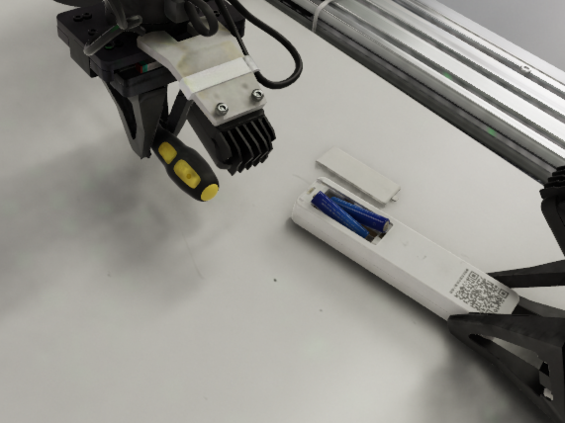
Question: Which one's nearer, the white remote control located at (419, 271) or the surface at (193, 109)? Tell me briefly.
Answer: The surface at (193, 109) is in front.

Question: Which one's nearer, the surface at (296, 187) or the surface at (399, 419)? Tell me briefly.
Answer: The surface at (399, 419) is in front.

Question: Depth reading at the surface at (204, 297) (centimetres)? Tell me briefly.
Answer: I'd say 42.1 cm.

Question: The surface at (124, 369) — depth (centimetres)? Tell me briefly.
Answer: Maybe 37.9 cm.

Question: i need the depth for the surface at (196, 359)
I need it in centimetres. Tell me briefly.
Answer: About 39.2 cm.

Question: So is the surface at (108, 311) further from the camera than 70 cm, would you say? Write 1 for yes and 0 for no.
Answer: 0

